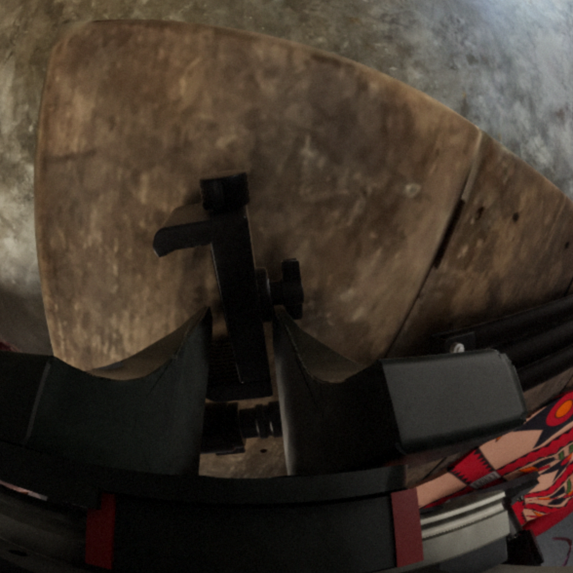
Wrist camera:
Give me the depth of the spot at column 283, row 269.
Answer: About 123 millimeters
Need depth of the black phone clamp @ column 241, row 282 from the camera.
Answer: About 109 millimeters
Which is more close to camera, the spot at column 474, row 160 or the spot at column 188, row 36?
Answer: The spot at column 188, row 36
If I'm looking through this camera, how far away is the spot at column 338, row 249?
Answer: About 142 millimeters
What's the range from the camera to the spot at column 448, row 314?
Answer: About 175 millimeters
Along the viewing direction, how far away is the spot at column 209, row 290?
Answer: About 142 millimeters
